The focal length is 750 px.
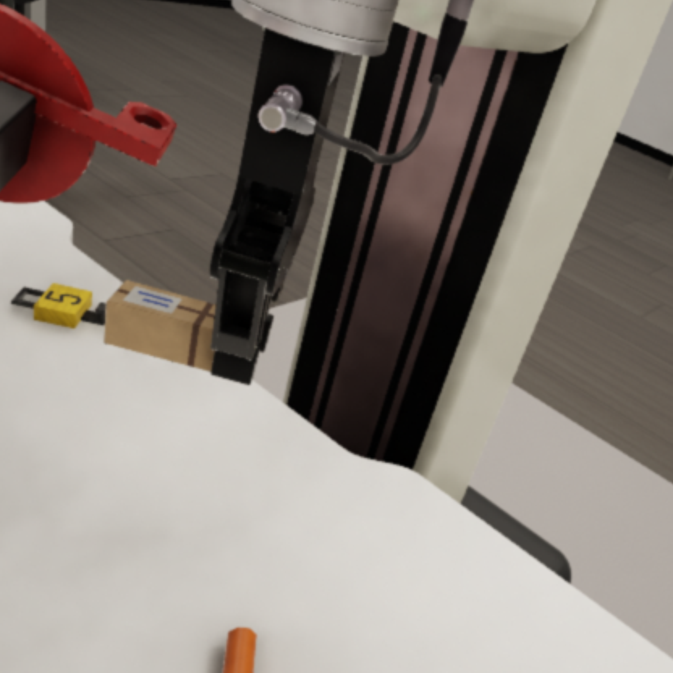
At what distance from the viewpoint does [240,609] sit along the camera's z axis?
1.207 ft

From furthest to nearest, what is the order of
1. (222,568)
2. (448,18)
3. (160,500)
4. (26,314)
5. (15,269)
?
(15,269), (26,314), (160,500), (222,568), (448,18)

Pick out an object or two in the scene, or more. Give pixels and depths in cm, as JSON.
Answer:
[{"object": "parcel", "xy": [138, 330], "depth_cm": 34.7}, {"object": "orange pointed cylinder", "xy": [237, 665], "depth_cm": 32.5}]

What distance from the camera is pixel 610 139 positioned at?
0.727m

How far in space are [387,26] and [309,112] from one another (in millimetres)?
41

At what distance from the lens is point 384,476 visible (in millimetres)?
478

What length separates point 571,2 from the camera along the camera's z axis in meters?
0.529

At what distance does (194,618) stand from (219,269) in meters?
0.174

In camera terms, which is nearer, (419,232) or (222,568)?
(222,568)

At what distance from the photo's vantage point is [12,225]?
25.79 inches

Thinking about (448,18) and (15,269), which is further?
(15,269)

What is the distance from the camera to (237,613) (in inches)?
14.37

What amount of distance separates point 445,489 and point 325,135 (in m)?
0.699

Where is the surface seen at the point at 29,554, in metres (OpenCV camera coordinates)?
(-0.147, 0.106, 0.372)

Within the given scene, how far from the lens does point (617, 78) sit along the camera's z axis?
66.6 cm

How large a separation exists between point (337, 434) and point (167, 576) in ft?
1.695

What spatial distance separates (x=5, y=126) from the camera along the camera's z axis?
189mm

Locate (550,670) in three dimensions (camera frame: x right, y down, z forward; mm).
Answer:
(111, 173, 372)
